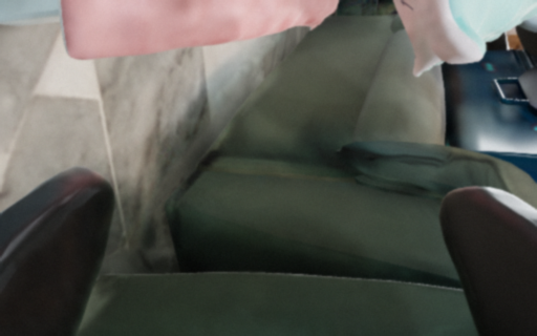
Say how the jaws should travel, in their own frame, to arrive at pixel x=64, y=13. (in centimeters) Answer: 5.8 centimeters to the left, 3.3 centimeters up, 3.6 centimeters forward
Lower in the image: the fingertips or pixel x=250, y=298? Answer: pixel x=250, y=298
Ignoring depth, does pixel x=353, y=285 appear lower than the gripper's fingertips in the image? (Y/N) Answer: Y
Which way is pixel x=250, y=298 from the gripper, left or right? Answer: left
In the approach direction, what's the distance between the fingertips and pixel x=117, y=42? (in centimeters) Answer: 4.6 centimeters
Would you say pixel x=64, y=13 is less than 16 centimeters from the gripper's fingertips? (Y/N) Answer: Y
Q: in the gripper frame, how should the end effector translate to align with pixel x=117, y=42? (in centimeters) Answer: 4.8 centimeters to the left, 2.3 centimeters up
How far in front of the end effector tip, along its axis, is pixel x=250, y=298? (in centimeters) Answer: 27.3 centimeters
